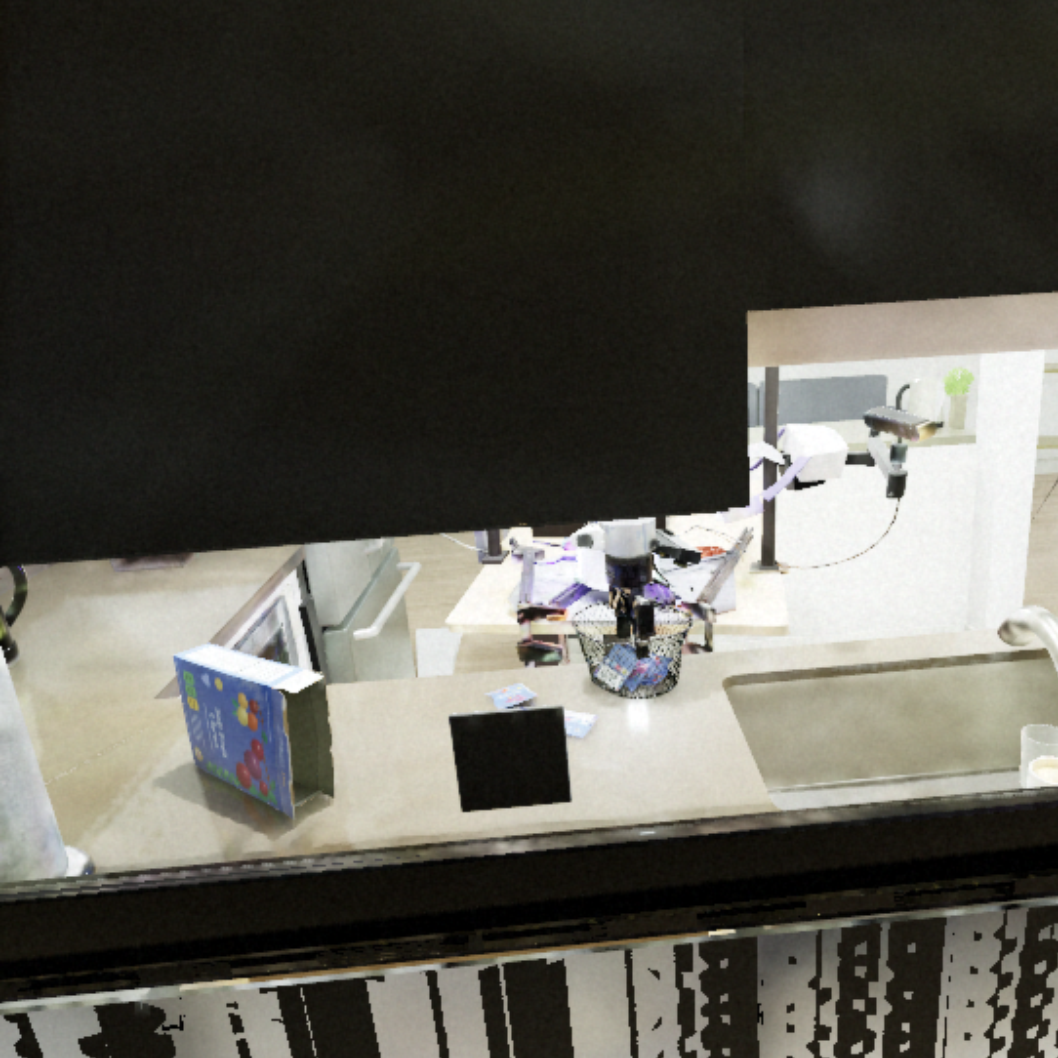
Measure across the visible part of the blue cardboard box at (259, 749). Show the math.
Actual span ≈ 19.6 cm
Edge pixels: (247, 653), (266, 802)
Span in the image = sqrt((266 - 247)^2 + (802 - 653)^2) = 150 px
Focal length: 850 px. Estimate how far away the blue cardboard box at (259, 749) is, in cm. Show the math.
Distance = focal length * actual span / span in the image = 850 * 19.6 / 150 = 111.1 cm
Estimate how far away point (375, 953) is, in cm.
86.5
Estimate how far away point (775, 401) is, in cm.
182.1
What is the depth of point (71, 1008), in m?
0.87
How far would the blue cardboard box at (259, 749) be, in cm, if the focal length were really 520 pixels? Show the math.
Distance = focal length * actual span / span in the image = 520 * 19.6 / 150 = 67.9 cm
